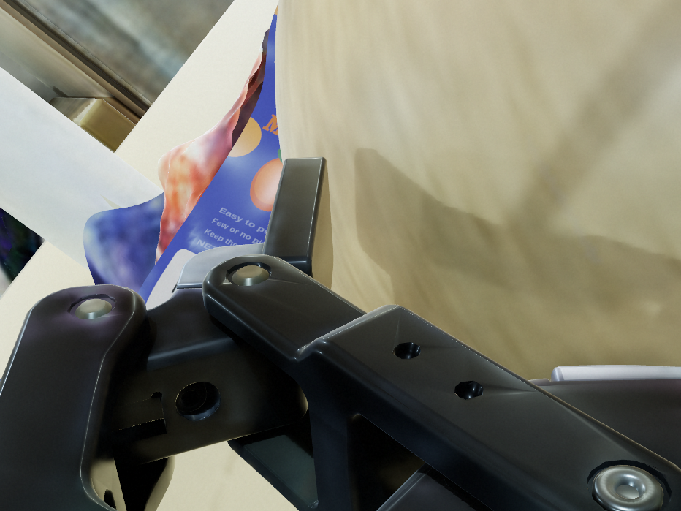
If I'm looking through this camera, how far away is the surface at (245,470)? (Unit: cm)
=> Its depth is about 44.0 cm.
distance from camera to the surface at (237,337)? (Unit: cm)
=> 11.3 cm from the camera.
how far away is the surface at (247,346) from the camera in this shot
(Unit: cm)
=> The depth is 11.3 cm.
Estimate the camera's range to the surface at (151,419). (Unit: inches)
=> I'd say 4.5 in.
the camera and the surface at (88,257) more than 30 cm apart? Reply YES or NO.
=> YES.
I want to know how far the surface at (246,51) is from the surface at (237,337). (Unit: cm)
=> Just about 87.9 cm.
